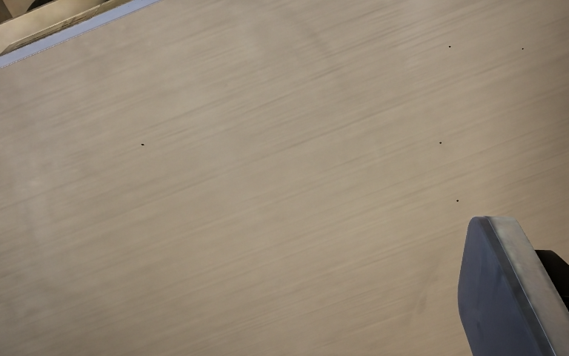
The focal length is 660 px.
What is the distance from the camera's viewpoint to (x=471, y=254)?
110 mm

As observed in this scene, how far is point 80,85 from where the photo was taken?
1.247 feet

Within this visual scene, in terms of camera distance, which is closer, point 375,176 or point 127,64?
point 127,64

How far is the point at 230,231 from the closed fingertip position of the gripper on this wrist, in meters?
0.309

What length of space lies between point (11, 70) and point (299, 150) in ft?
0.573

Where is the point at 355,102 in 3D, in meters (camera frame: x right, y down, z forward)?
(0.044, -0.046, 0.403)

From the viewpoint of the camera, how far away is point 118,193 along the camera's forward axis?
1.357ft

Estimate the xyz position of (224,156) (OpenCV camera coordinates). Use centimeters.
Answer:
(-3.7, -1.3, 41.0)

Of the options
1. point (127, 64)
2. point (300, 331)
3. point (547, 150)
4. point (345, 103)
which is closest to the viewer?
point (127, 64)

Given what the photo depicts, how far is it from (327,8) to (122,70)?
0.123m

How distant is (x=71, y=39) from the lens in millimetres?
368

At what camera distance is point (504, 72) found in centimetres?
40.4

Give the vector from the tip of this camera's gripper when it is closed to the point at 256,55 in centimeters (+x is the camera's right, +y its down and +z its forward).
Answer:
(-0.5, -7.9, 25.5)

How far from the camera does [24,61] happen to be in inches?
14.59

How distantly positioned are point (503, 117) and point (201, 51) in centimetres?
19.4

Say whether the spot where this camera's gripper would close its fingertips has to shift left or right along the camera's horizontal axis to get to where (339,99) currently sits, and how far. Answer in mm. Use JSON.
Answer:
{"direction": "right", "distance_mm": 45}

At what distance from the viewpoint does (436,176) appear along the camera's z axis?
1.417ft

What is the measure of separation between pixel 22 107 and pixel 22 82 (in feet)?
0.049

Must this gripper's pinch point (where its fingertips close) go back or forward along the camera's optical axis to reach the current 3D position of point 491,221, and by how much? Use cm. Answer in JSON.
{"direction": "back", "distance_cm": 2.2}

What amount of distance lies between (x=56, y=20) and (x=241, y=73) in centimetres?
46.8

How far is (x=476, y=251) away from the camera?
10.7 cm

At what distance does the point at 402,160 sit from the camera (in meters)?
0.424

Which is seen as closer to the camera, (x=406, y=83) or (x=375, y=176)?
(x=406, y=83)

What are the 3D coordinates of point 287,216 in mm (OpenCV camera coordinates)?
(2, 25, 434)

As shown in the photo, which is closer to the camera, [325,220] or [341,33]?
[341,33]

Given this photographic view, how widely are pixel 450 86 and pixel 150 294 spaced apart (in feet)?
0.793

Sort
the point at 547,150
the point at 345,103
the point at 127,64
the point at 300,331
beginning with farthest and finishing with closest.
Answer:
the point at 300,331
the point at 547,150
the point at 345,103
the point at 127,64
